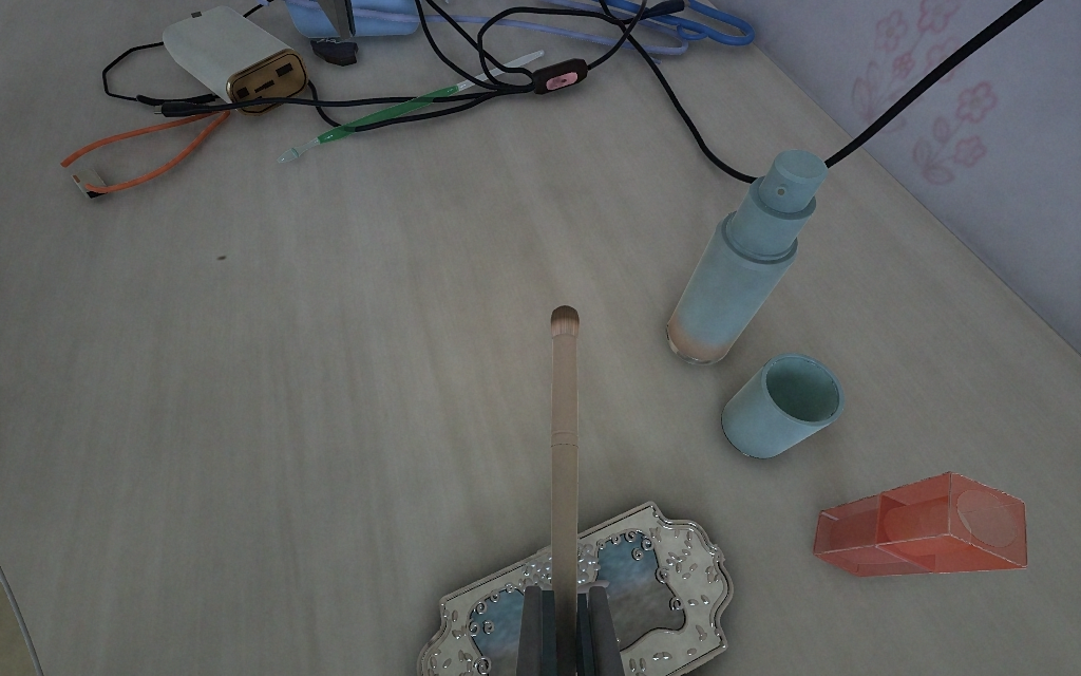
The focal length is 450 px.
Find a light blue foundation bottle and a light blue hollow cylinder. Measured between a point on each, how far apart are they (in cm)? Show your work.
Light blue foundation bottle: pixel (703, 336), depth: about 21.7 cm
Light blue hollow cylinder: pixel (786, 418), depth: about 17.4 cm
Difference across the image: about 3.6 cm
Depth difference = 21.7 - 17.4 = 4.3 cm
Straight-line distance = sqrt(difference across the image^2 + depth difference^2) = sqrt(3.6^2 + 4.3^2) = 5.6 cm
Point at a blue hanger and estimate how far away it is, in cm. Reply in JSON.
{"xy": [734, 19], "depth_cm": 39.8}
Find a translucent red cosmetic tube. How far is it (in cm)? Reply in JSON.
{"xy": [972, 536], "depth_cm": 12.8}
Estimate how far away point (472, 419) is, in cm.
22.4
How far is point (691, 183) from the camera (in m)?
0.31
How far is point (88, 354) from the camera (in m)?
0.24
